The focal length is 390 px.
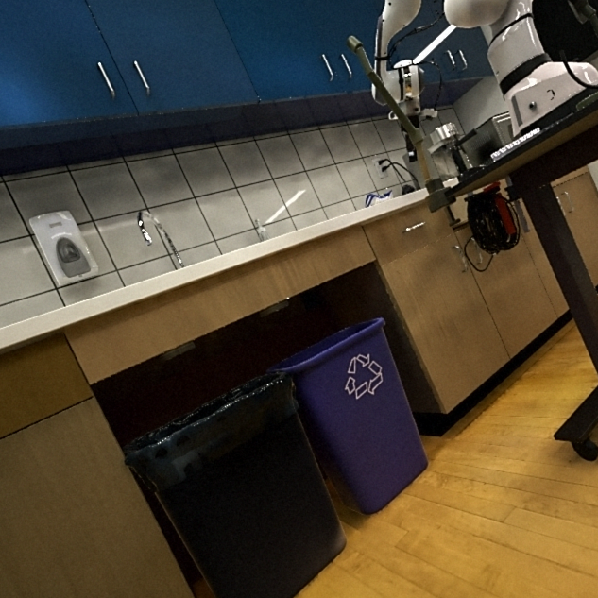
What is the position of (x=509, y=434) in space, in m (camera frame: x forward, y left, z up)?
(1.191, -0.673, -0.431)

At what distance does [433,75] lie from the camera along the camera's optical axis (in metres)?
2.073

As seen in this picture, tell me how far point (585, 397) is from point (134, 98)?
5.688 ft

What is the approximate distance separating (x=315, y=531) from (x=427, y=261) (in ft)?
3.177

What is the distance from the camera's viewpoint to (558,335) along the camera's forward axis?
70.86 inches

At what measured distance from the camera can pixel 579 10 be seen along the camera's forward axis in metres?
1.127

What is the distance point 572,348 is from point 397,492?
1048 mm

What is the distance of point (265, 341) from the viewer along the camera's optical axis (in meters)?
1.503

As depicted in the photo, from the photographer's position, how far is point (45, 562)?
779 mm

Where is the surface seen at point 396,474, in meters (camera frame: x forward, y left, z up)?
(1.158, -0.299, -0.537)

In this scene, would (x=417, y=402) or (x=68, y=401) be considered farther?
(x=417, y=402)

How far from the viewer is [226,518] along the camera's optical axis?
903 millimetres

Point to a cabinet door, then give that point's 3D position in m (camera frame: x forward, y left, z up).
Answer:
(448,352), at (1.381, -0.543, -0.197)

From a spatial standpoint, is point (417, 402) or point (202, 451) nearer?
point (202, 451)

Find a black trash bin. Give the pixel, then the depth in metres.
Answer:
(254,441), 0.965 metres

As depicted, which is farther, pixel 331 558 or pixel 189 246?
pixel 189 246

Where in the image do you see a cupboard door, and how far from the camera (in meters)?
(282,51), 1.641 meters

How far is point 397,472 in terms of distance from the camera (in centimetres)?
116.0

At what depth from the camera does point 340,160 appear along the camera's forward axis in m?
2.153

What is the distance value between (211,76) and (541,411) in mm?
1628

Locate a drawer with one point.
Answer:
(36, 374)
